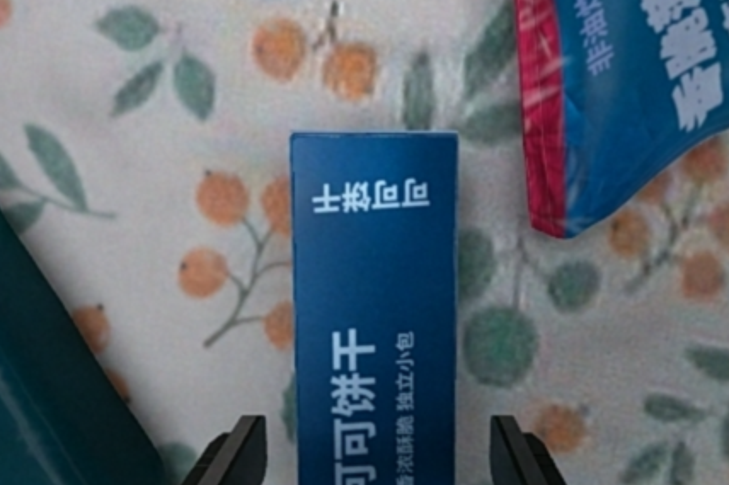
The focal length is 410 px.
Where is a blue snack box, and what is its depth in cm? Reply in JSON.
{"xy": [392, 300], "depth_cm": 12.6}
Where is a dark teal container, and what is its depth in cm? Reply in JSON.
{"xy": [43, 458], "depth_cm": 14.0}
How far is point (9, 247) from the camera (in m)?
0.161
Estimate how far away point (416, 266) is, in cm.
12.5
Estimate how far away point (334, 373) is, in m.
0.127
